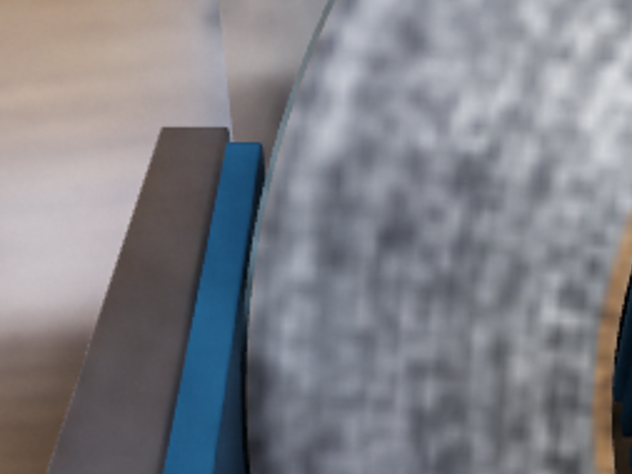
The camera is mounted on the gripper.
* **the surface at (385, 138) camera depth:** 7.3 cm
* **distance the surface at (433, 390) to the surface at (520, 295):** 0.9 cm
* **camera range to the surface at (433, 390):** 7.5 cm
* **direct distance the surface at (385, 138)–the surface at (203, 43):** 6.0 cm
